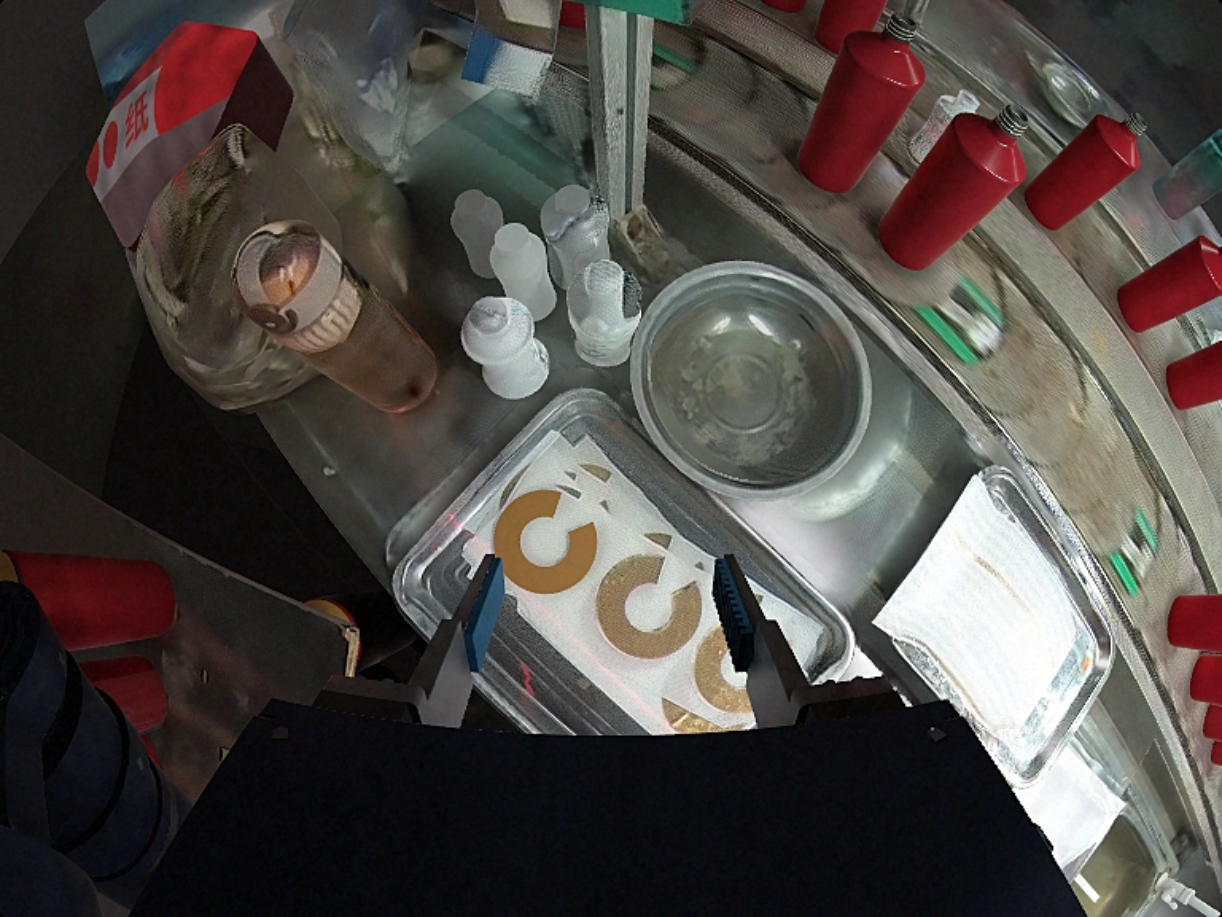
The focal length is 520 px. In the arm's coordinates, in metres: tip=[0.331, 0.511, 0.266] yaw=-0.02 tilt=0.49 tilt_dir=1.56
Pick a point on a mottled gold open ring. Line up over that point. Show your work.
Mottled gold open ring: at (707, 666)
Spot straight below the gripper: (611, 558)
Gap right in the picture ≈ 0.080 m
Gap up in the picture ≈ -0.091 m
Picture right, in the arm's axes = (cos(yaw), sin(yaw)) = (cos(-0.02), sin(-0.02)) = (1.000, -0.020)
Picture up, in the arm's axes = (-sin(yaw), cos(yaw)) = (0.020, 1.000)
Move = gap right * picture right + gap up * picture up = 0.080 * (1.000, -0.020) + (-0.091) * (0.020, 1.000) = (0.078, -0.093) m
New position = tip + move = (0.331, 0.511) + (0.078, -0.093) = (0.409, 0.418) m
Length of the move = sqrt(0.078^2 + (-0.093)^2) = 0.121 m
Already lined up (within 0.02 m)? 0.121 >= 0.02, so no
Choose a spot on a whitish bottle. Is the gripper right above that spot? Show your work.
Whitish bottle: at (605, 341)
Spot straight below the gripper: (611, 558)
Gap right in the picture ≈ -0.004 m
Gap up in the picture ≈ 0.166 m
Picture right, in the arm's axes = (cos(yaw), sin(yaw)) = (cos(-0.02), sin(-0.02)) = (1.000, -0.020)
Picture up, in the arm's axes = (-sin(yaw), cos(yaw)) = (0.020, 1.000)
Move = gap right * picture right + gap up * picture up = -0.004 * (1.000, -0.020) + 0.166 * (0.020, 1.000) = (-0.001, 0.166) m
New position = tip + move = (0.331, 0.511) + (-0.001, 0.166) = (0.330, 0.677) m
Length of the move = sqrt((-0.001)^2 + 0.166^2) = 0.166 m
Lined up (within 0.02 m)? 0.166 >= 0.02, so no
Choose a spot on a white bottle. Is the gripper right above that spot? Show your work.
White bottle: at (509, 333)
Spot straight below the gripper: (611, 558)
Gap right in the picture ≈ -0.073 m
Gap up in the picture ≈ 0.160 m
Picture right, in the arm's axes = (cos(yaw), sin(yaw)) = (cos(-0.02), sin(-0.02)) = (1.000, -0.020)
Picture up, in the arm's axes = (-sin(yaw), cos(yaw)) = (0.020, 1.000)
Move = gap right * picture right + gap up * picture up = -0.073 * (1.000, -0.020) + 0.160 * (0.020, 1.000) = (-0.070, 0.161) m
New position = tip + move = (0.331, 0.511) + (-0.070, 0.161) = (0.261, 0.672) m
Length of the move = sqrt((-0.070)^2 + 0.161^2) = 0.176 m
Lined up (within 0.02 m)? 0.176 >= 0.02, so no
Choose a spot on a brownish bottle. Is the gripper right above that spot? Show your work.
Brownish bottle: at (315, 287)
Spot straight below the gripper: (611, 558)
Gap right in the picture ≈ -0.162 m
Gap up in the picture ≈ 0.145 m
Picture right, in the arm's axes = (cos(yaw), sin(yaw)) = (cos(-0.02), sin(-0.02)) = (1.000, -0.020)
Picture up, in the arm's axes = (-sin(yaw), cos(yaw)) = (0.020, 1.000)
Move = gap right * picture right + gap up * picture up = -0.162 * (1.000, -0.020) + 0.145 * (0.020, 1.000) = (-0.159, 0.148) m
New position = tip + move = (0.331, 0.511) + (-0.159, 0.148) = (0.172, 0.659) m
Length of the move = sqrt((-0.159)^2 + 0.148^2) = 0.217 m
Lined up (within 0.02 m)? 0.217 >= 0.02, so no
